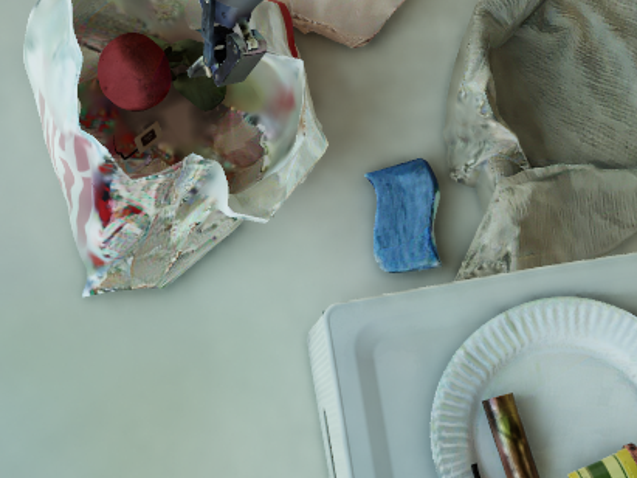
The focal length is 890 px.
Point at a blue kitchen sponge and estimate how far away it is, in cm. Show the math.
Position in the image: (406, 197)
Endpoints: (399, 163), (412, 271)
Apparent size = sqrt((412 - 399)^2 + (271 - 163)^2) = 109 px
Actual size: about 11.6 cm
Depth = focal length * actual size / apparent size = 890 * 11.6 / 109 = 94.7 cm
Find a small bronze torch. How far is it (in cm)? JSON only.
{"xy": [509, 422], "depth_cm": 72.0}
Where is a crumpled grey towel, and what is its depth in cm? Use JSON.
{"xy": [569, 120], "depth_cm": 92.3}
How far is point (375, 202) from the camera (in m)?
0.943
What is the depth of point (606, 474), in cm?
69.5
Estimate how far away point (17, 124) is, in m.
0.999
